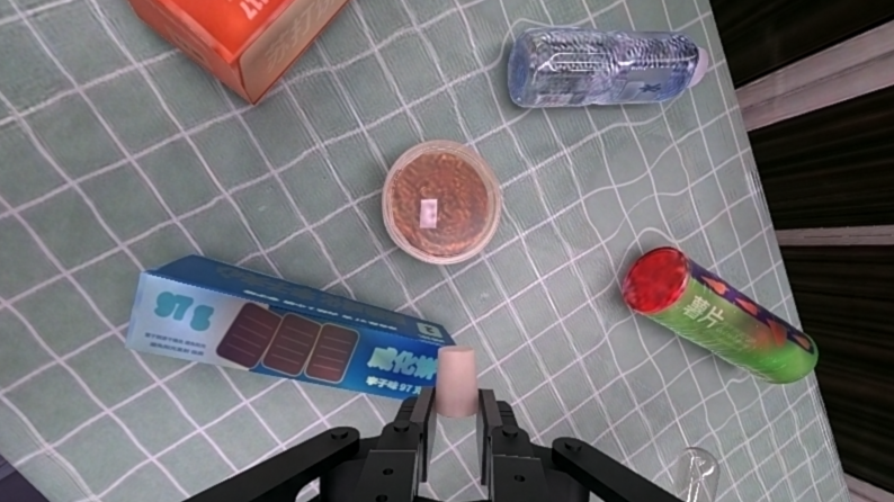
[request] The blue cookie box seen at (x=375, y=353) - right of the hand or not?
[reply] no
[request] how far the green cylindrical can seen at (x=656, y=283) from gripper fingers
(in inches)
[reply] roughly 10 in
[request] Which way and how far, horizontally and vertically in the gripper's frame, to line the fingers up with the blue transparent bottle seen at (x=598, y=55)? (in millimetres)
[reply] right 104 mm and up 221 mm
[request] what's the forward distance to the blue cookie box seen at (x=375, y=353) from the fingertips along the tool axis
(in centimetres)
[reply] roughly 10 cm
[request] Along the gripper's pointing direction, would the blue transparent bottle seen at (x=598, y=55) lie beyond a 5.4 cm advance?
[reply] yes
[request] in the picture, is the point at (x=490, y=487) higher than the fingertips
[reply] no
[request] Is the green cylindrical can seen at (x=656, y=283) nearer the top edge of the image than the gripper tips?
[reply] yes
